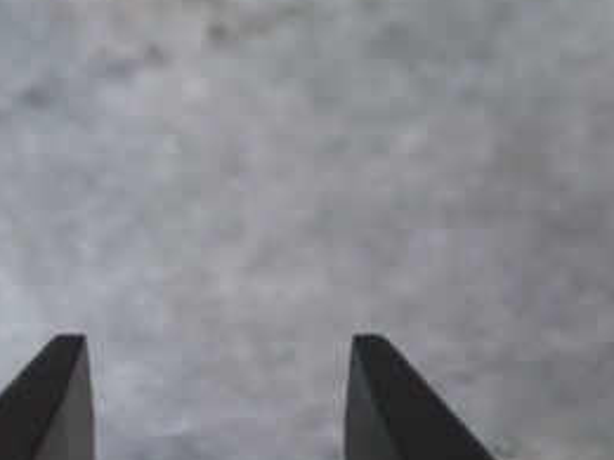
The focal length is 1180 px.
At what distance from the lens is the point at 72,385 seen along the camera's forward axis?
0.328 ft

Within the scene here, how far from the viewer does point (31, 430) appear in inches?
3.45

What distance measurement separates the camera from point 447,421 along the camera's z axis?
92mm

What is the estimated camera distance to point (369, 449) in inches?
3.89

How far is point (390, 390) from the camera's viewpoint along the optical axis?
0.321ft
